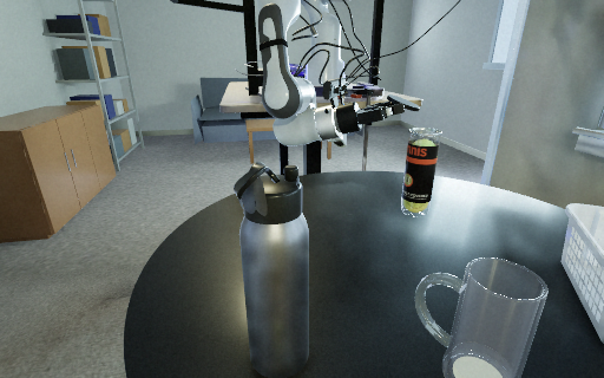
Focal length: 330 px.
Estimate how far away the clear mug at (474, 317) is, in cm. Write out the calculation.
True span: about 13.5 cm
Endpoints: (419, 317), (540, 317)
Span in the image = 540 - 419 = 121 px
Depth = focal length * true span / span in the image = 330 * 13.5 / 121 = 36.8 cm
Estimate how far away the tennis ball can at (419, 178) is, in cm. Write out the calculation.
True span: about 22.5 cm
Endpoints: (416, 217), (425, 127)
Span in the image = sqrt((425 - 416)^2 + (217 - 127)^2) = 90 px
Depth = focal length * true span / span in the image = 330 * 22.5 / 90 = 82.5 cm
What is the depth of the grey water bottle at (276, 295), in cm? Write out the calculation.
True span: about 7.6 cm
Endpoints: (244, 295), (308, 295)
Span in the image = 308 - 244 = 64 px
Depth = focal length * true span / span in the image = 330 * 7.6 / 64 = 39.2 cm
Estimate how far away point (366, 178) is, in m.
1.104
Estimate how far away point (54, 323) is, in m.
1.514
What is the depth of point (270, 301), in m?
0.366
